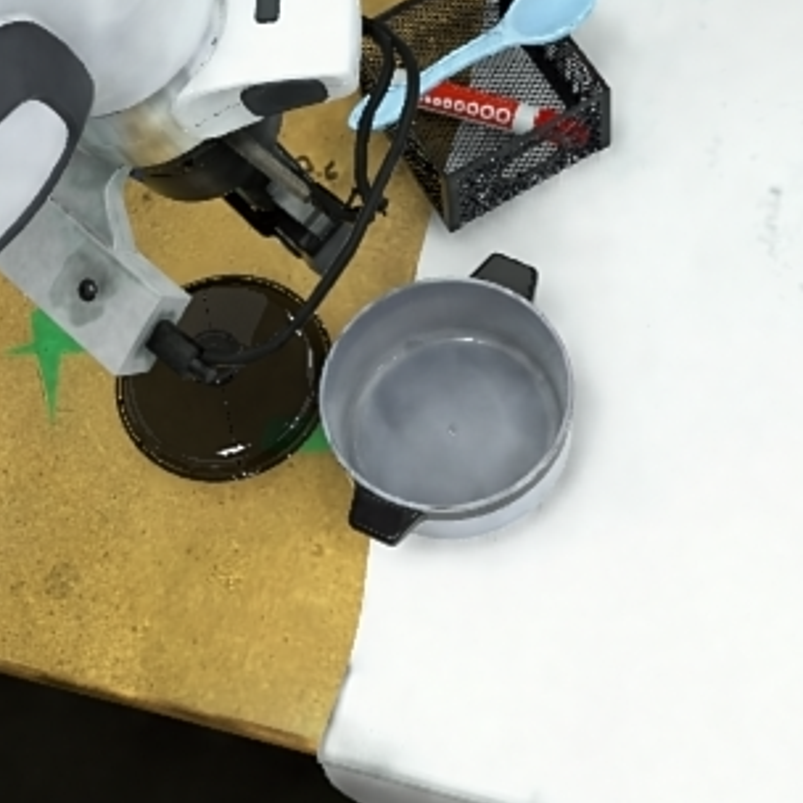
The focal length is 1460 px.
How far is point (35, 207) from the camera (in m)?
0.490
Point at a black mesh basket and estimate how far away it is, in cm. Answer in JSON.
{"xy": [445, 199], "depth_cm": 78.4}
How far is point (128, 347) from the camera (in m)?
0.555
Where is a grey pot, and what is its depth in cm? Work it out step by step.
Location: (442, 463)
Edge pixels: (406, 284), (489, 533)
Span in pixels = √((489 − 406)² + (533 − 284)²) = 262 px
Physical span ≈ 13.3 cm
Distance from the camera = focal length × physical span ÷ span in pixels = 1460 × 13.3 ÷ 262 = 74.1 cm
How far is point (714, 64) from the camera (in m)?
0.818
